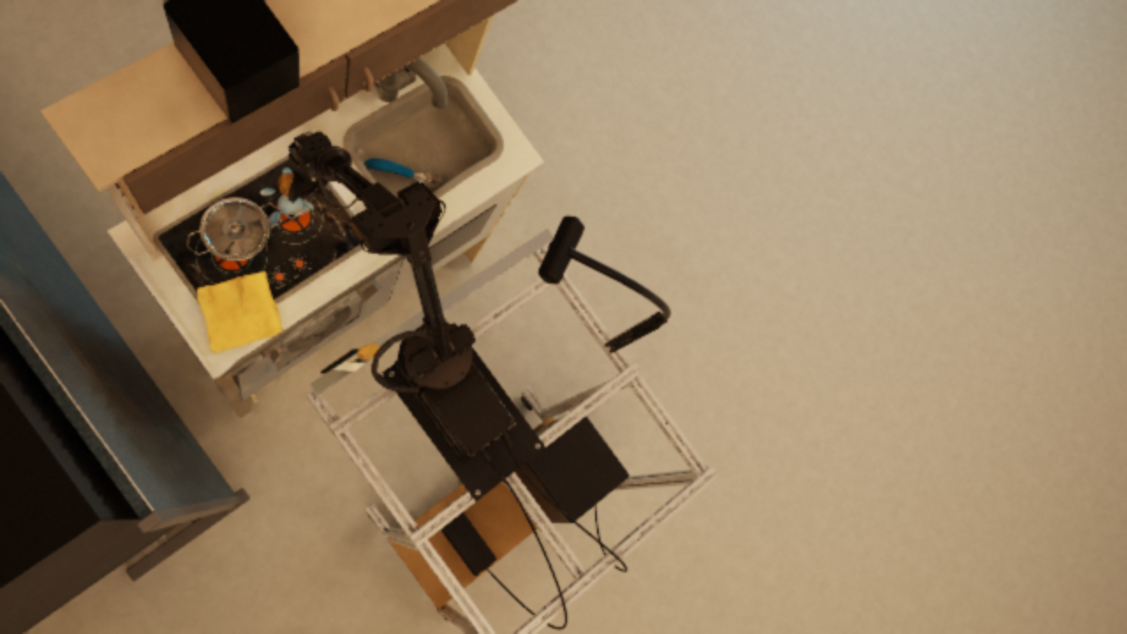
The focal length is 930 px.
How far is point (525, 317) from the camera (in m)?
2.286
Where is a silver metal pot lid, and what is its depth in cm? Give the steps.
Pixel: (243, 222)
Opposite edges: (207, 229), (262, 229)
Size in the image = 262 - 207 = 55 px
Physical size ≈ 8.1 cm
Depth = focal length × physical size / size in the image = 930 × 8.1 / 55 = 137.0 cm
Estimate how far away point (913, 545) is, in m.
2.433
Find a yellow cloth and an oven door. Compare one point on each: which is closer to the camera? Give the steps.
Yellow cloth: pixel (240, 310), depth ≈ 144.4 cm
Oven door: pixel (337, 323), depth ≈ 164.1 cm
Depths: 144.4 < 164.1
Closer to the camera: yellow cloth
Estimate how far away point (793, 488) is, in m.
2.378
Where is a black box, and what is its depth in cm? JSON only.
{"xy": [233, 41], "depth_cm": 100.2}
